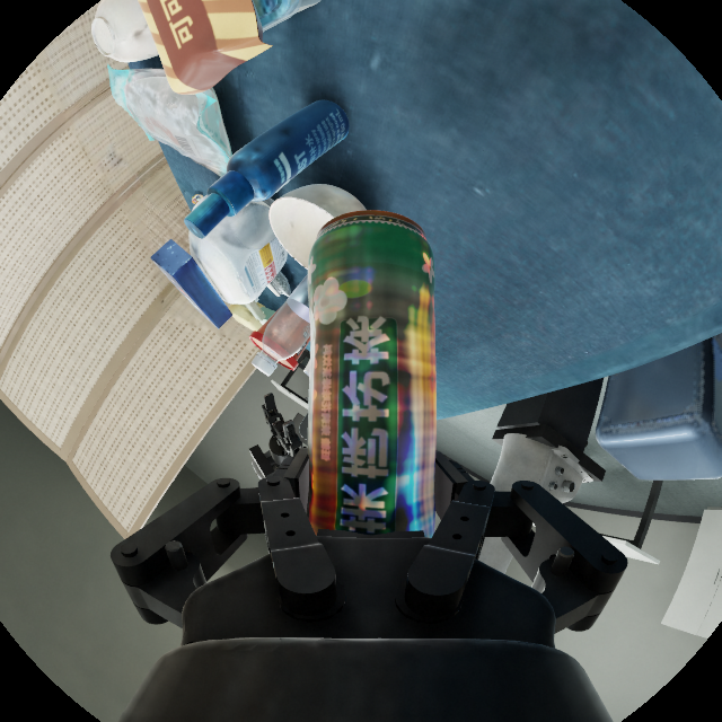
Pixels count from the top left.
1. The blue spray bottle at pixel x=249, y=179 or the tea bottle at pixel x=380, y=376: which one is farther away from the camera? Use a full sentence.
In this photo, of the blue spray bottle at pixel x=249, y=179 and the tea bottle at pixel x=380, y=376, the more distant one is the blue spray bottle.
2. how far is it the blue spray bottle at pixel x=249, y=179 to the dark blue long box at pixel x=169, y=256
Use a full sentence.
The vector from the blue spray bottle at pixel x=249, y=179 to the dark blue long box at pixel x=169, y=256 has a length of 195 mm.
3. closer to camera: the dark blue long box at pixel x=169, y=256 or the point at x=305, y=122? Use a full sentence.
When the dark blue long box at pixel x=169, y=256 and the point at x=305, y=122 are compared by distance to the camera, the closer is the point at x=305, y=122.
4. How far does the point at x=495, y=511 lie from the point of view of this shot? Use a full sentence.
Along the camera's viewing axis, the point at x=495, y=511 is 94 mm out.
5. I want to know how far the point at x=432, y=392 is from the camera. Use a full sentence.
Looking through the camera, the point at x=432, y=392 is about 128 mm away.
